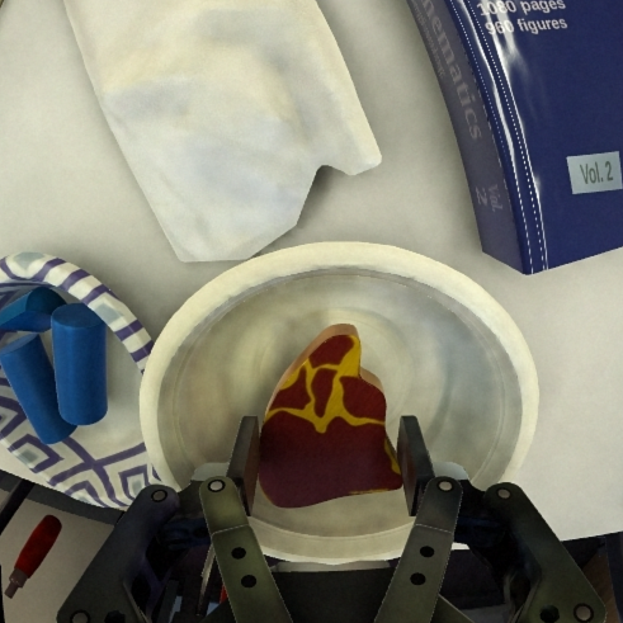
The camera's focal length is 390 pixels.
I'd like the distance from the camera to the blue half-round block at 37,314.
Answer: Relative to the camera, the blue half-round block at 37,314 sits at a depth of 15.7 cm.
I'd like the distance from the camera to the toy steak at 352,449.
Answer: Relative to the camera, the toy steak at 352,449 sits at a depth of 15.0 cm.
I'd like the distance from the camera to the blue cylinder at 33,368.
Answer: Relative to the camera, the blue cylinder at 33,368 sits at a depth of 17.1 cm.
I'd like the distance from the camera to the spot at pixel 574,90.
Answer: Relative to the camera, the spot at pixel 574,90 sits at a depth of 9.8 cm.
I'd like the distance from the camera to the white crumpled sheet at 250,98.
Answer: Relative to the camera, the white crumpled sheet at 250,98 sits at a depth of 12.8 cm.
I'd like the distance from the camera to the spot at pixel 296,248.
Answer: Relative to the camera, the spot at pixel 296,248 sits at a depth of 11.0 cm.
